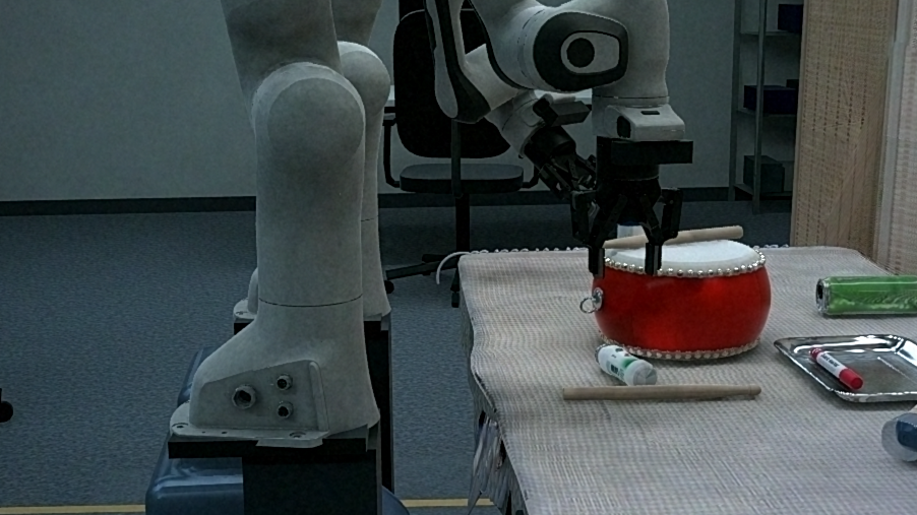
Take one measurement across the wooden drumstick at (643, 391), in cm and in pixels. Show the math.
Actual size ≈ 23.5 cm
Edges: (562, 394), (761, 389)
Size in the image = √((761 − 562)² + (394 − 389)²) = 199 px
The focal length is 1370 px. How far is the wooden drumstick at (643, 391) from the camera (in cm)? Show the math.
Depth = focal length × actual size / size in the image = 1370 × 23.5 / 199 = 161.8 cm
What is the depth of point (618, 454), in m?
1.421
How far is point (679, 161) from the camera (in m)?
1.547
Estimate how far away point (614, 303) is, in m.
1.775
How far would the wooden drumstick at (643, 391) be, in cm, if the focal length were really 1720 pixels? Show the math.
Depth = focal length × actual size / size in the image = 1720 × 23.5 / 199 = 203.1 cm
